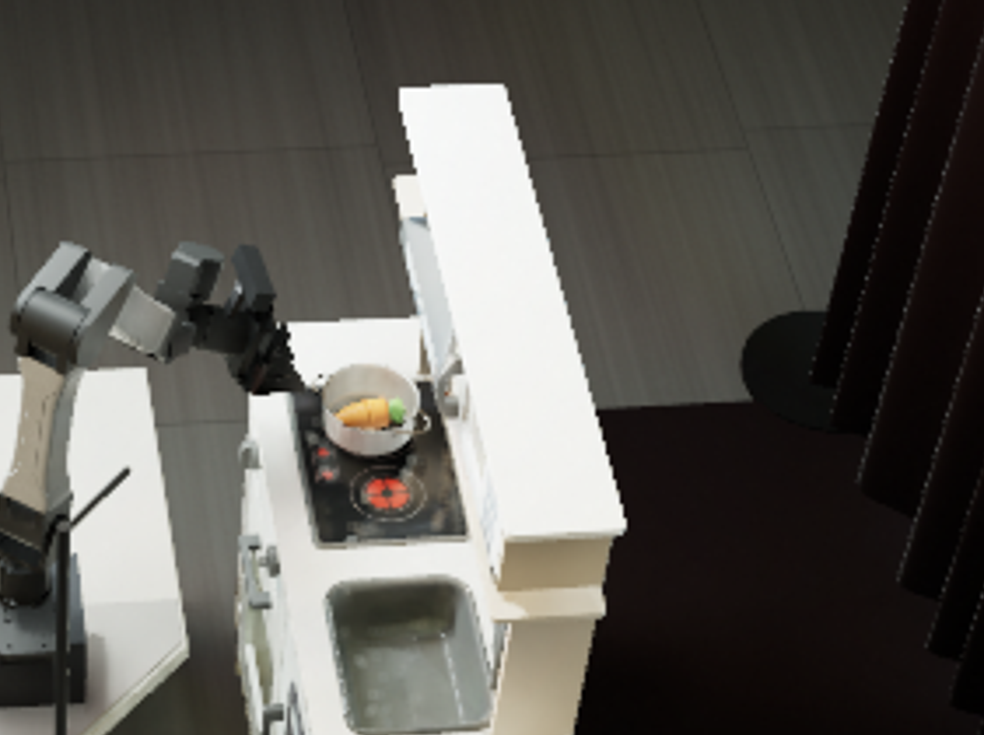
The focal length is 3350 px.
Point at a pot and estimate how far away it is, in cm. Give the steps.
Location: (390, 379)
Edges: (326, 423), (420, 392)
Size in pixels = √((420 - 326)² + (423 - 392)²) = 99 px
Actual size ≈ 12.6 cm
Depth = focal length · actual size / size in pixels = 3350 · 12.6 / 99 = 426.4 cm
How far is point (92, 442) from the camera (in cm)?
425.5
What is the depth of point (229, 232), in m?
5.19
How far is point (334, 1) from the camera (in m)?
5.60
